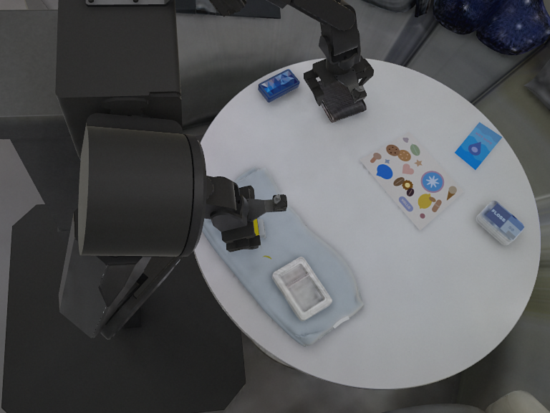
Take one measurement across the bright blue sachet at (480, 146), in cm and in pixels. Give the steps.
Physical size ~ 6.5 cm
Opposite edges: (467, 136), (489, 153)
Size in the image = sqrt((489 - 467)**2 + (153 - 136)**2) = 28 px
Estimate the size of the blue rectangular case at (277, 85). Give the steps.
Physical size ~ 9.4 cm
Opposite edges: (261, 94), (295, 76)
Size in the image = sqrt((295 - 261)**2 + (94 - 76)**2) = 38 px
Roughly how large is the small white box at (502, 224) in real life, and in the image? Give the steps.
Physical size ~ 9.1 cm
Opposite edges: (484, 208), (516, 237)
Size in the image = sqrt((516 - 484)**2 + (237 - 208)**2) = 43 px
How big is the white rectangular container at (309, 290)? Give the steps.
Physical size ~ 11.4 cm
Opposite edges: (286, 264), (317, 312)
Size in the image = sqrt((317 - 286)**2 + (312 - 264)**2) = 57 px
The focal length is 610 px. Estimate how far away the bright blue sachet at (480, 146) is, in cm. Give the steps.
Distance = focal length * physical size / size in the image = 610 * 6.5 / 28 = 141.6 cm
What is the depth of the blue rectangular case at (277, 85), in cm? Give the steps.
Distance = focal length * physical size / size in the image = 610 * 9.4 / 38 = 150.9 cm
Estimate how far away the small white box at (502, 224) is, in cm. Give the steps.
Distance = focal length * physical size / size in the image = 610 * 9.1 / 43 = 129.1 cm
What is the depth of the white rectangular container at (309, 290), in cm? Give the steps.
Distance = focal length * physical size / size in the image = 610 * 11.4 / 57 = 122.0 cm
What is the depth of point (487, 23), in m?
1.843
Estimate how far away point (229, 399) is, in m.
1.568
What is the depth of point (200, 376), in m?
1.581
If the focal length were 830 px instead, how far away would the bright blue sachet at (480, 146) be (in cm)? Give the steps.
Distance = focal length * physical size / size in the image = 830 * 6.5 / 28 = 192.7 cm
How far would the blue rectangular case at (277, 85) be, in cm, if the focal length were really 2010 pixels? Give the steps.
Distance = focal length * physical size / size in the image = 2010 * 9.4 / 38 = 497.2 cm
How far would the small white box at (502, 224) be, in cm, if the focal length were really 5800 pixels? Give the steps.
Distance = focal length * physical size / size in the image = 5800 * 9.1 / 43 = 1227.4 cm
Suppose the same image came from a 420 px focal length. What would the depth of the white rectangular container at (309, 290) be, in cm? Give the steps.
Distance = focal length * physical size / size in the image = 420 * 11.4 / 57 = 84.0 cm
